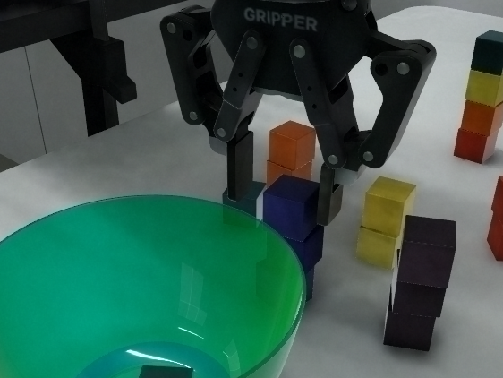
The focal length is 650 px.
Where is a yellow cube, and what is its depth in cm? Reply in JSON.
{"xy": [396, 196], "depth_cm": 40.6}
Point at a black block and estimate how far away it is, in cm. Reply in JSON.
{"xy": [409, 337], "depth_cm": 36.2}
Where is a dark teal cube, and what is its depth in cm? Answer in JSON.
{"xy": [499, 45], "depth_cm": 49.8}
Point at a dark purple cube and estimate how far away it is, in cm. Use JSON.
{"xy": [422, 237], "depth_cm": 32.2}
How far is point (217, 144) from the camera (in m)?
0.37
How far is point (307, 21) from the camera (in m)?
0.30
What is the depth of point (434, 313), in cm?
34.9
